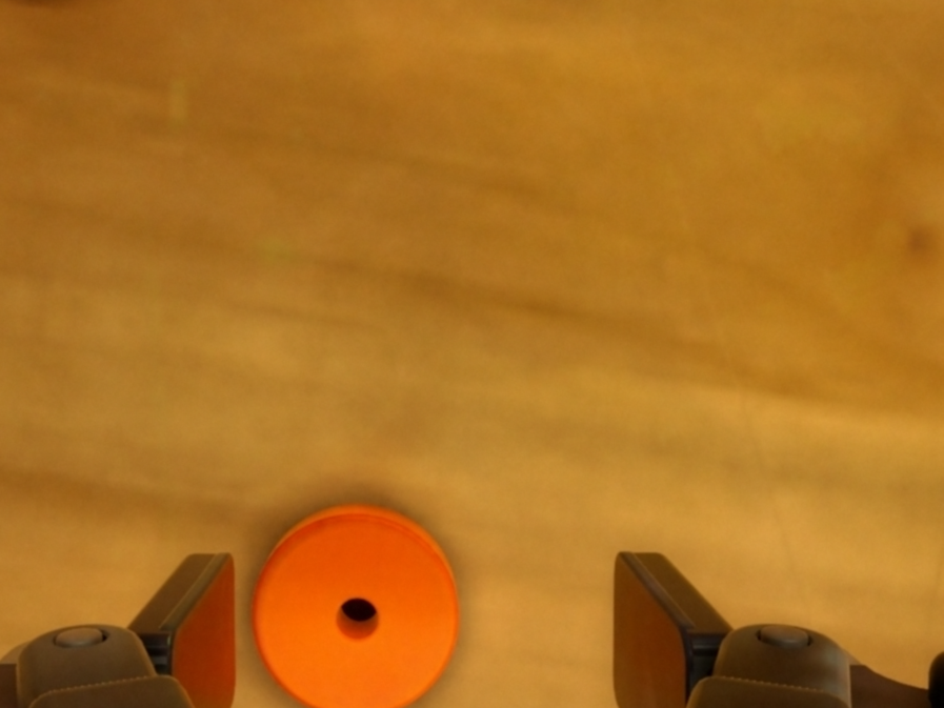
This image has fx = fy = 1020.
Input: distance gripper fingertips→the orange ring near (413, 645)? Use a full sentence.
Output: The gap between the jaw tips and the orange ring near (413, 645) is about 3.4 centimetres.
Input: Gripper vs the spot at (338, 655) in the camera picture: move up or move down to point straight at it? Use a full sentence.
Output: In the wrist camera frame, the gripper points at the spot at (338, 655) by going down.
Input: How far away from the fingertips is the spot at (900, 136)? Reply in plain English.
Output: Straight-line range from the fingertips to the spot at (900, 136): 12.3 centimetres.
Input: For alignment with the spot at (338, 655), would you move the gripper left or right? Use a full sentence.
Output: Horizontally, the spot at (338, 655) is offset from the gripper to the left.
